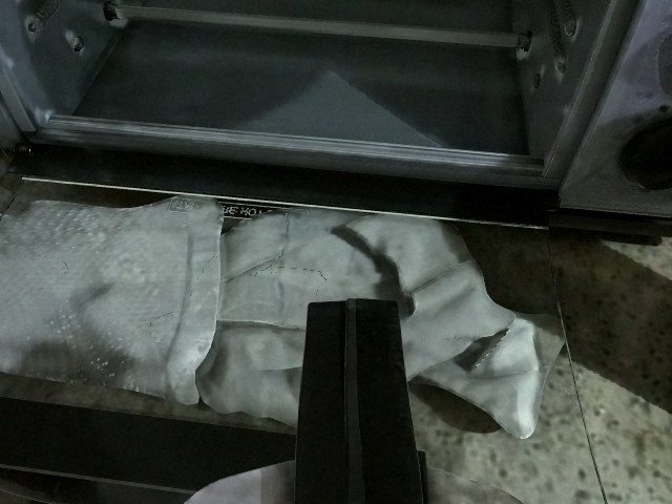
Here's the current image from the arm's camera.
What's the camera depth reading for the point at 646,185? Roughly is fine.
9 inches
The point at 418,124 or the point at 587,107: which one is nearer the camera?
The point at 587,107
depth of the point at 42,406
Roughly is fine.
8 inches
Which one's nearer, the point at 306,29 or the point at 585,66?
The point at 585,66
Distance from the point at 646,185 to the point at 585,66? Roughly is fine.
2 inches
